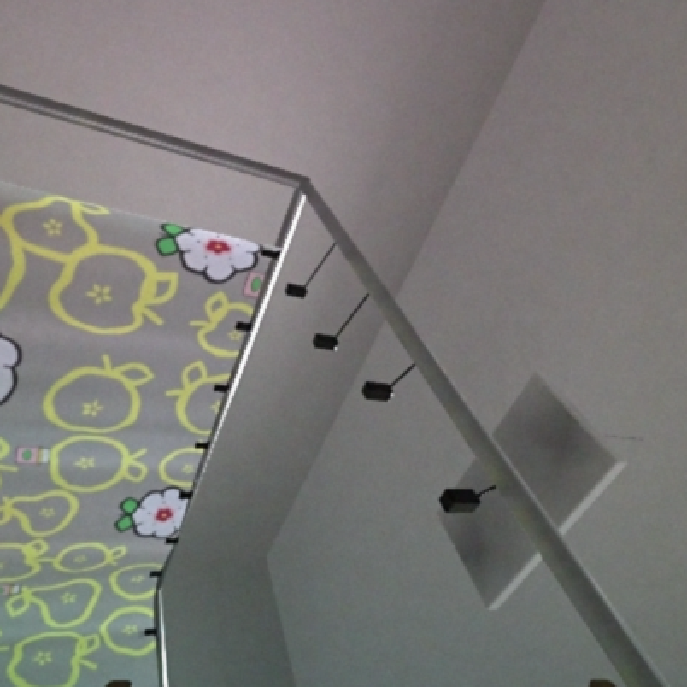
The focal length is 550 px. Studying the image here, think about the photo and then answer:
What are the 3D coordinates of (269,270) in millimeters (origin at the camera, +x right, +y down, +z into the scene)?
(-126, -123, 943)

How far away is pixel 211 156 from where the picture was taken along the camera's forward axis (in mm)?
798

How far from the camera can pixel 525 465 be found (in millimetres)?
1585

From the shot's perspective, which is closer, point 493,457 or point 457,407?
point 493,457

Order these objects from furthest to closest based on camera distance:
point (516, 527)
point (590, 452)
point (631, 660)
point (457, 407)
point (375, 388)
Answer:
1. point (516, 527)
2. point (590, 452)
3. point (375, 388)
4. point (457, 407)
5. point (631, 660)

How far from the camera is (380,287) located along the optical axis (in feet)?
2.02

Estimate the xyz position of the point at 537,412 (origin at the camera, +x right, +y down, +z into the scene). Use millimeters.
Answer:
(550, 197, 1574)

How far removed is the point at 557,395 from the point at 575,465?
19.3cm

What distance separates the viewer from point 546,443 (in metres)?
1.53

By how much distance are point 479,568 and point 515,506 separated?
143.9cm

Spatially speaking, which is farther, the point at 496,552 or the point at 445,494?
the point at 496,552

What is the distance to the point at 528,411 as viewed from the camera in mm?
1602

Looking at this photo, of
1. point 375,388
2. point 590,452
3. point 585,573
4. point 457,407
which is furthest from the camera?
point 590,452

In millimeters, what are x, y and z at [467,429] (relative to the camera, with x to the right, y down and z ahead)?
(101, 71, 452)

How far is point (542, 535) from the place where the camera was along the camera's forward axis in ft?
1.23

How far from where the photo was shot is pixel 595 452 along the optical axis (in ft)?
4.58

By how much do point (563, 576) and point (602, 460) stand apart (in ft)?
3.76

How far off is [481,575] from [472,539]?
4.14 inches

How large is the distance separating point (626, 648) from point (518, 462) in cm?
135.0

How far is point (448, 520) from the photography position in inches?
72.35

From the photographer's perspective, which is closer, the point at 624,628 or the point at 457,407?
the point at 624,628

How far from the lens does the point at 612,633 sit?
323mm

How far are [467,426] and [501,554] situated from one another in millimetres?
1336
